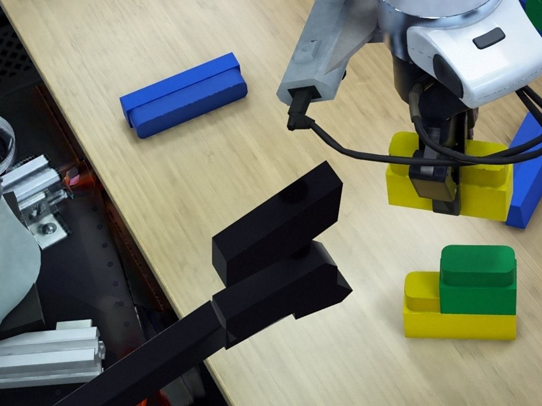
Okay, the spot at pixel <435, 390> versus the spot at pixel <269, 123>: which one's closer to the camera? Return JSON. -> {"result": "spot at pixel <435, 390>"}
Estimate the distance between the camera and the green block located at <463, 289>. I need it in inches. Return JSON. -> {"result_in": 42.8}
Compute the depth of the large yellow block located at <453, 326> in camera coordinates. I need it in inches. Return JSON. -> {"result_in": 44.5}
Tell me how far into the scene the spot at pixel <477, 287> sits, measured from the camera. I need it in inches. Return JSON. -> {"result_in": 42.7}
